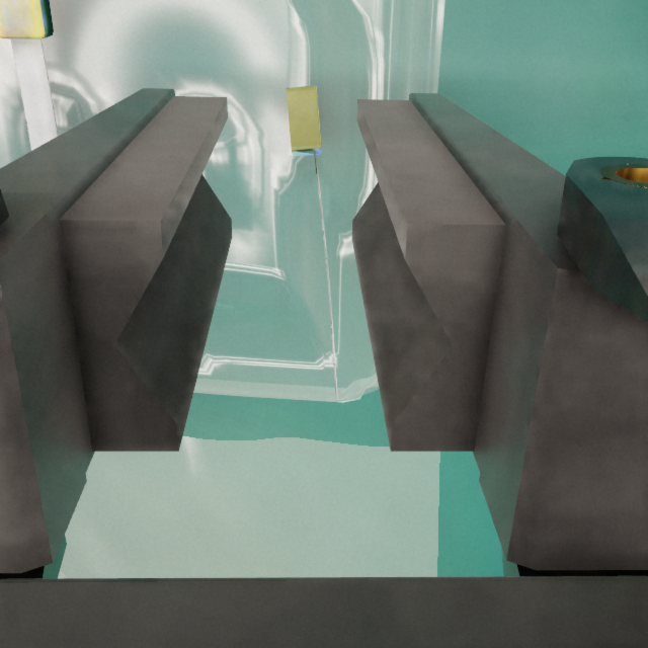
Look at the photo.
Q1. From the fingertips, how far forward (along the gripper axis) is the yellow rectangular block @ (307, 130)? Measure in inches.
A1. 1.1 in

Q2. Which way should I jog the tool to line it up with the surface at (464, 468), left or right?
A2. right

Q3. Report fingertip-to-surface at (606, 85) range. Measure in inches.
A3. 3.1 in

